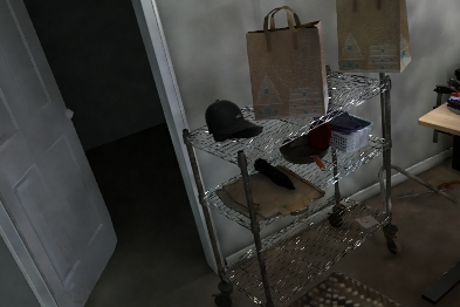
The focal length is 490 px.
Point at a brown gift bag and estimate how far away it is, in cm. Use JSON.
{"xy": [299, 67], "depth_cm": 196.0}
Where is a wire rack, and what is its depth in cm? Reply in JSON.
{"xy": [225, 290], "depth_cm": 246.8}
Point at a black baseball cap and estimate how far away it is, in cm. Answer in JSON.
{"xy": [218, 120], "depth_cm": 187.7}
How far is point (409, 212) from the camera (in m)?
3.052
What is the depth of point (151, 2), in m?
2.040
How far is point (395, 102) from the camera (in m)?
3.040
